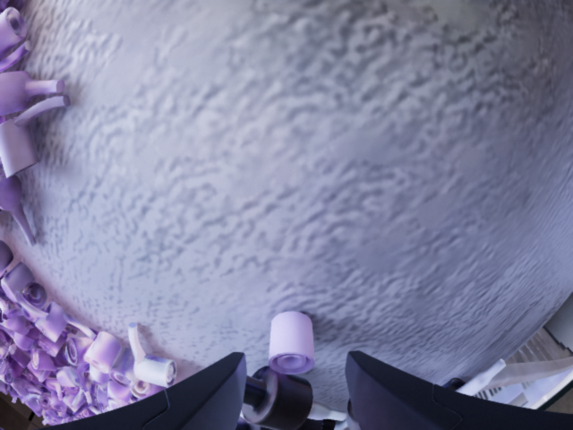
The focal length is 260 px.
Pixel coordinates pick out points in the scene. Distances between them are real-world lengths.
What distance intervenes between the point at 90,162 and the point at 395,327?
133 millimetres

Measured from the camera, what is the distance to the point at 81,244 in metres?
0.081

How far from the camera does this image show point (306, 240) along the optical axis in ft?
0.253

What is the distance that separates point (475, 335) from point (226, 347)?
0.440 ft

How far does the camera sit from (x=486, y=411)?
25mm

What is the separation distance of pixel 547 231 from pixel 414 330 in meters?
0.082

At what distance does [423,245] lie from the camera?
7.8 centimetres

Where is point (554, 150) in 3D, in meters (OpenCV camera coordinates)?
(0.107, -0.026, 0.059)

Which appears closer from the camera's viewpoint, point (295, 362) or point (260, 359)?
point (295, 362)

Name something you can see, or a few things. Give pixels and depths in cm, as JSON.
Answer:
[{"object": "purple cap", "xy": [290, 336], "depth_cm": 7.9}]

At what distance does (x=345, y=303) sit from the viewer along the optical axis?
0.292 feet

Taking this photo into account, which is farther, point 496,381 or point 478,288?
point 496,381

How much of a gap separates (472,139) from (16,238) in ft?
0.682

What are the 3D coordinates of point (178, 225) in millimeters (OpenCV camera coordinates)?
(-34, 3, 76)

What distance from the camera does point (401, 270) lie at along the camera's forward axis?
82 millimetres

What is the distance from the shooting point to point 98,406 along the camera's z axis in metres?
0.127

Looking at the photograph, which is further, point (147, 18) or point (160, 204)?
point (160, 204)

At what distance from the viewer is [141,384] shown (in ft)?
0.353
